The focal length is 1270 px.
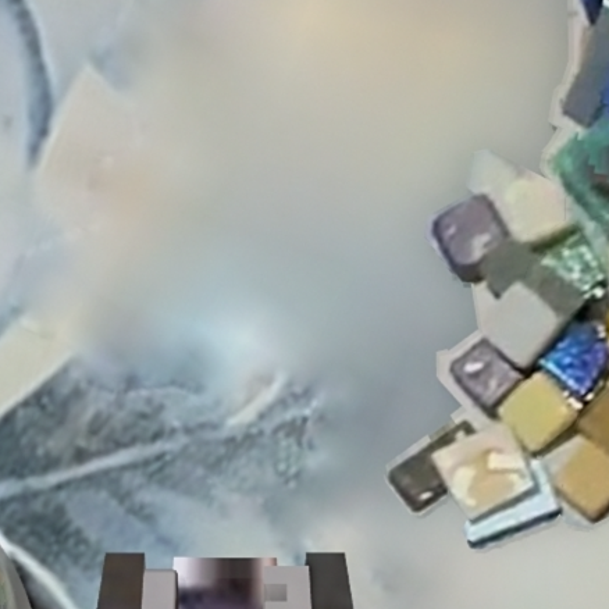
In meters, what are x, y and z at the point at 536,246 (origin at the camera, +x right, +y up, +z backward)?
(0.044, 0.011, -0.245)

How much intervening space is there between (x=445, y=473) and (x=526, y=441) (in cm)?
1.7

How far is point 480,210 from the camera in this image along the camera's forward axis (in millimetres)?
243

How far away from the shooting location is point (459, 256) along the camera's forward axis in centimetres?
24.4

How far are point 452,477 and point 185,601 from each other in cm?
14.3

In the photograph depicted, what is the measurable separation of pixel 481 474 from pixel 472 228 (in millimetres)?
49

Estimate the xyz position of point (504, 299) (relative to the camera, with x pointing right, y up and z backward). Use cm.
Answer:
(3.8, 0.1, -24.6)

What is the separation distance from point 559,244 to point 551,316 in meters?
0.014

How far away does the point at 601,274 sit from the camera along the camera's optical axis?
9.68 inches

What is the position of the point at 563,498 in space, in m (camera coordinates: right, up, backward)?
(0.052, -0.039, -0.255)

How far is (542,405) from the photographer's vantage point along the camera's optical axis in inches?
9.86

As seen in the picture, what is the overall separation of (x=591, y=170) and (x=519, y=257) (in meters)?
0.021

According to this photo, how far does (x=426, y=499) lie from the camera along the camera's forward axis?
25.3 cm

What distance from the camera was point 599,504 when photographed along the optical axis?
0.255 metres

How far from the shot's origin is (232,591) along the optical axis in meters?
0.115

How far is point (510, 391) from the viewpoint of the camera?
25.0cm

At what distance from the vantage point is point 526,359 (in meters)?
0.248
